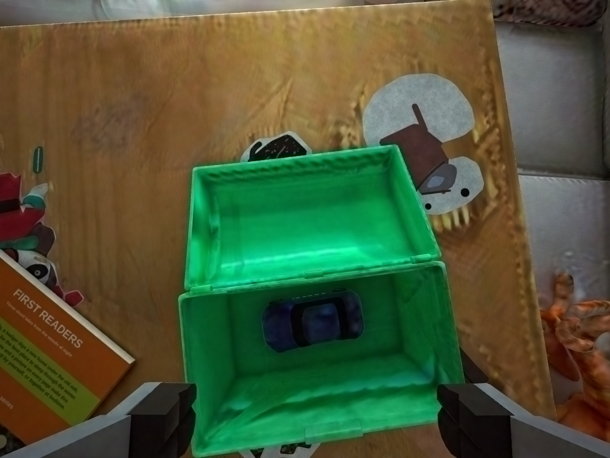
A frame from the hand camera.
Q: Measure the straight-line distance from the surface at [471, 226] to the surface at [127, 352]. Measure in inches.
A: Just about 10.8 inches.
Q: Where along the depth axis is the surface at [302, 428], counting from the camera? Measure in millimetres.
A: Maybe 120 millimetres.
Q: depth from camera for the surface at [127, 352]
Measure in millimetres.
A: Roughly 171 millimetres.
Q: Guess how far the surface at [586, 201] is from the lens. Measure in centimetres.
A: 73.1 centimetres or so.
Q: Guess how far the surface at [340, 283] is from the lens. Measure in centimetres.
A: It's about 17.7 centimetres away.
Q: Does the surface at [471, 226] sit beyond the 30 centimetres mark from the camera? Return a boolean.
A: false
